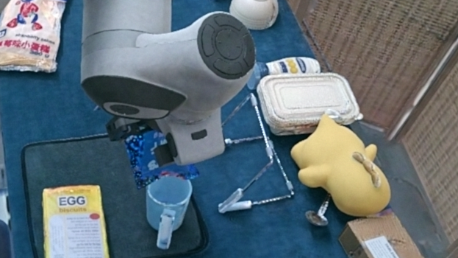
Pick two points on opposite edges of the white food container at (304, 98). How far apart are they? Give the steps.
True span ≈ 18.5 cm
Edges: (264, 101), (353, 95)
Span in the image = √((353 − 264)² + (101 − 95)²) = 89 px
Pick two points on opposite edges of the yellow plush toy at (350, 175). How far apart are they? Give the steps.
True span ≈ 18.7 cm
Edges: (308, 137), (385, 206)
Span in the image = √((385 − 308)² + (206 − 137)²) = 103 px
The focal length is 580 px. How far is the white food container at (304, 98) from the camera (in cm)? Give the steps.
Distance from the camera = focal length × true span ÷ span in the image = 580 × 18.5 ÷ 89 = 120.6 cm
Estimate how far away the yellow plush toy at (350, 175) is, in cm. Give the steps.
Distance from the camera = focal length × true span ÷ span in the image = 580 × 18.7 ÷ 103 = 105.3 cm
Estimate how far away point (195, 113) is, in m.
0.68
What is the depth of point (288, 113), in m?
1.13
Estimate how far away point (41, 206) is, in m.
1.05
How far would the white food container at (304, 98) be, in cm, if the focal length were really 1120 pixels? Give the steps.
Distance from the camera = focal length × true span ÷ span in the image = 1120 × 18.5 ÷ 89 = 232.8 cm
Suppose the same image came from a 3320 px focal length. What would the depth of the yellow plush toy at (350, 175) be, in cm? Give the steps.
Distance from the camera = focal length × true span ÷ span in the image = 3320 × 18.7 ÷ 103 = 602.8 cm
